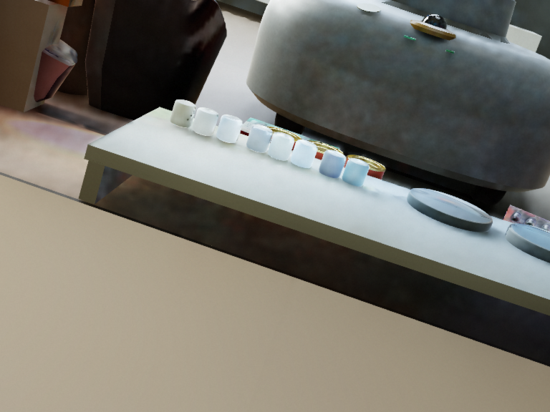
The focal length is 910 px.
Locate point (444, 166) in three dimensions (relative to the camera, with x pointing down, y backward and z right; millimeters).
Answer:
(-61, -1406, 261)

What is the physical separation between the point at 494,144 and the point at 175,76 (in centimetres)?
49.5

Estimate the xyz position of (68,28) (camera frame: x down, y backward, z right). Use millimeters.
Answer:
(-256, -1312, -297)

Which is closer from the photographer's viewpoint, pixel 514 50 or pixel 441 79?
pixel 441 79

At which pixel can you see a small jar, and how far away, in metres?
(280, 147), 1.116 metres

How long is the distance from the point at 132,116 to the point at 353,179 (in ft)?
1.27

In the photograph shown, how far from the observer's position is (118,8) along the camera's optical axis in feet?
4.16

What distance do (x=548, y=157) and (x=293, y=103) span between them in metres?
0.42

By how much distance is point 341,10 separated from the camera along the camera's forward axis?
1.40m

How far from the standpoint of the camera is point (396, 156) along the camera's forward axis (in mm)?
1417

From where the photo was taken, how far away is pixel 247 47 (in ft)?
8.10

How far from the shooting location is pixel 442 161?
4.603 ft

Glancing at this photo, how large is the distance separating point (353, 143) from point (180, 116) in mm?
390

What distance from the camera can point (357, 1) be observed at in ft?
4.69

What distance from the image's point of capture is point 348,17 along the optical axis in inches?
54.70

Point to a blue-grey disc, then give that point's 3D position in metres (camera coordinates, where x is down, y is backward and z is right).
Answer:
(536, 244), at (0.044, -1.050, 0.301)

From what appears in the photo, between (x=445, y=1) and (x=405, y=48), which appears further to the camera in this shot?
(x=445, y=1)

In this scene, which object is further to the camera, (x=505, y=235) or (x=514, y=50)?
(x=514, y=50)

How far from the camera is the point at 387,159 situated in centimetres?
160.6
